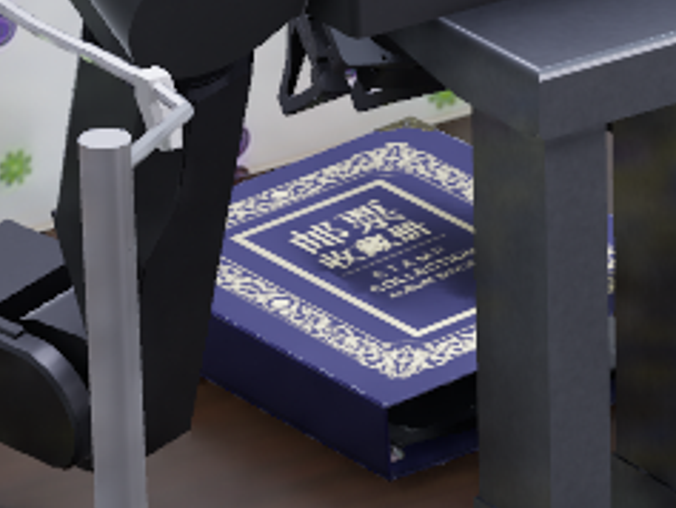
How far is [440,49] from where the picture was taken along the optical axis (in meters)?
3.923

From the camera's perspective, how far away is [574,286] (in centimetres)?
392.1

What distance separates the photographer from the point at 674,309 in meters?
3.984

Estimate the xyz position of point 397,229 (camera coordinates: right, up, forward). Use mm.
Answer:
(38, 15, 4569)

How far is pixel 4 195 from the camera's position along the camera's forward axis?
15.467 ft

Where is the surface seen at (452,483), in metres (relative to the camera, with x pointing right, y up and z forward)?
(0.069, -0.139, 4.371)

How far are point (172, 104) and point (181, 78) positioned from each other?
1.868ft

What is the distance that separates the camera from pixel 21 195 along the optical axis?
4.722 m

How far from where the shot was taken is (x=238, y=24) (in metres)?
3.885

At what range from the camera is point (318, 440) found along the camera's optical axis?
14.518 feet

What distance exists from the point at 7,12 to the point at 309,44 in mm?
994

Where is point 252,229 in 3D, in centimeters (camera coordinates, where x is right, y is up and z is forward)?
(-5.5, 1.5, 458.7)

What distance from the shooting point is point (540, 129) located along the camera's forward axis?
385.8 cm

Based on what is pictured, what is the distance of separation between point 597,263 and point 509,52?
135mm

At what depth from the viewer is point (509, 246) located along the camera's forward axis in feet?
12.906
